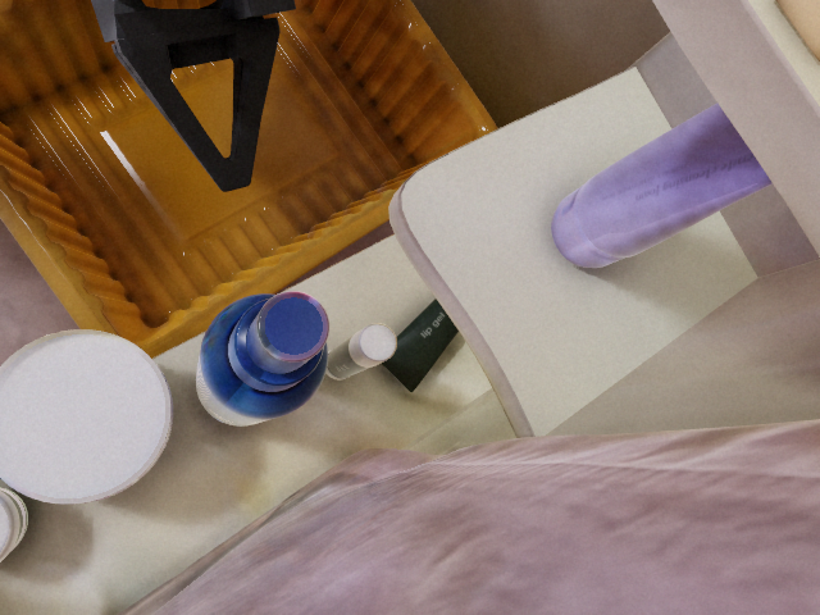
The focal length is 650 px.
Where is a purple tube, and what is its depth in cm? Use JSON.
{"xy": [668, 197], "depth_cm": 16.8}
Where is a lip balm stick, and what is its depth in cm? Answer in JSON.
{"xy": [338, 367], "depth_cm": 29.1}
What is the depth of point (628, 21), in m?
0.50
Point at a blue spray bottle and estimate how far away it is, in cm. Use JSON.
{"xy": [226, 355], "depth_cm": 19.9}
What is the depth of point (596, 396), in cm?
21.5
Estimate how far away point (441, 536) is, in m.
0.11
